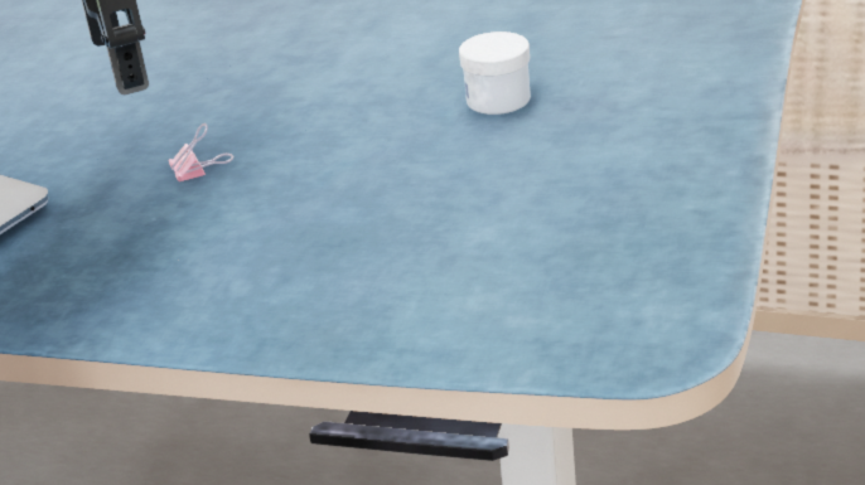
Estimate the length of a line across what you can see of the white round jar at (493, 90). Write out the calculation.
Physical size ~ 4.9 cm
Edge pixels: (465, 93), (529, 87)
Size in the image = sqrt((529 - 465)**2 + (93 - 87)**2) = 64 px
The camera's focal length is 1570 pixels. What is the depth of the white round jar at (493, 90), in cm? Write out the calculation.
Distance from the camera = focal length * physical size / size in the image = 1570 * 4.9 / 64 = 120.2 cm
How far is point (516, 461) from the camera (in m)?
1.379
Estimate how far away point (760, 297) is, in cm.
204.6
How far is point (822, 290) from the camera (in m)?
2.008
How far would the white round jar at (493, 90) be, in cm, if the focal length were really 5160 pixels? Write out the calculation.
Distance from the camera = focal length * physical size / size in the image = 5160 * 4.9 / 64 = 395.1 cm
